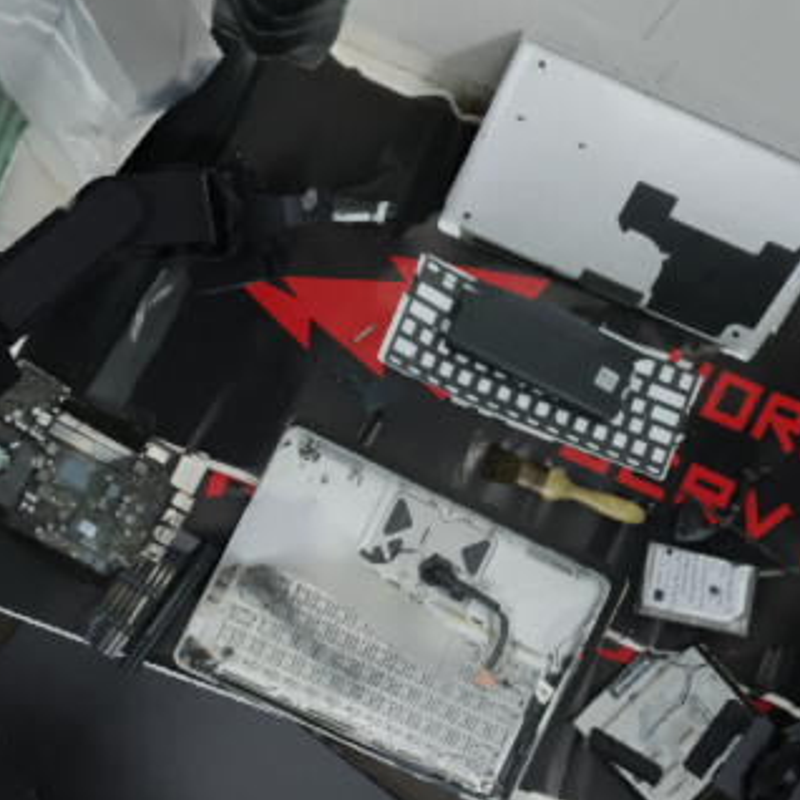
How wide is the silver laptop chassis, in feet? A rough figure will do.
approximately 1 ft

what is distance of the clear plastic bag to the camera
Report lengths in feet. A rough figure will do.
approximately 6 ft

Tell me how far into the scene the silver laptop chassis sits, measured from the camera. Report lengths in feet. A rough figure will do.
approximately 6 ft

